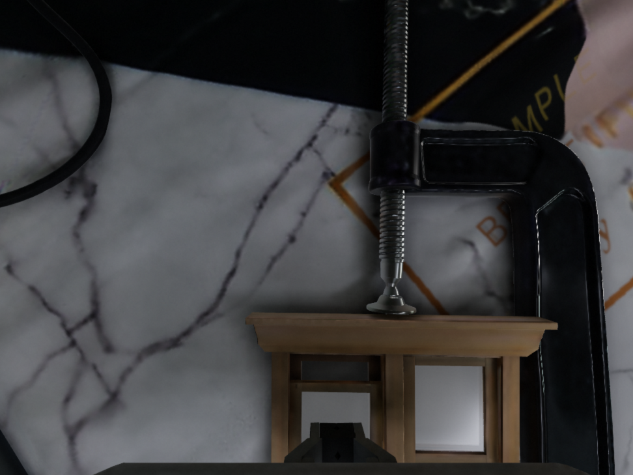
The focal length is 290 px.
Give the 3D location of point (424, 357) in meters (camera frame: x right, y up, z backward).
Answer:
(0.062, -0.068, -0.166)

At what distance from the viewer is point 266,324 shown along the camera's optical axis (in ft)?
0.505

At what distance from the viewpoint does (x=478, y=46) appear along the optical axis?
191 mm

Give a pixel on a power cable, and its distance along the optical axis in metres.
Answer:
[86,151], 0.182 metres

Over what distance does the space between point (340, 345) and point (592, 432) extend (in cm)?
15.0

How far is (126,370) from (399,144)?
0.685 ft

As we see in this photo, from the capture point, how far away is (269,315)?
0.160 m

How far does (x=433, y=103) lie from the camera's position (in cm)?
18.7

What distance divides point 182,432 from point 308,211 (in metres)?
0.154

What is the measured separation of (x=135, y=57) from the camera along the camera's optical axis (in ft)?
0.631

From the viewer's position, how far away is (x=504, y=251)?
0.182m

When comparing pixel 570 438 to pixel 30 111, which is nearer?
pixel 570 438

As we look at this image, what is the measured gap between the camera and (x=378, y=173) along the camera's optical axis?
0.164 metres

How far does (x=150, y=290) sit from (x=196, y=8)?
0.185 m

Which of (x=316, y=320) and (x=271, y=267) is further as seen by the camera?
(x=271, y=267)

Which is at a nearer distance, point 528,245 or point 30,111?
point 528,245

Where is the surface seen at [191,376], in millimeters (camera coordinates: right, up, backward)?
(-76, -85, -180)

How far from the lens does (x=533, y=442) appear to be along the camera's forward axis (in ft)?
0.526
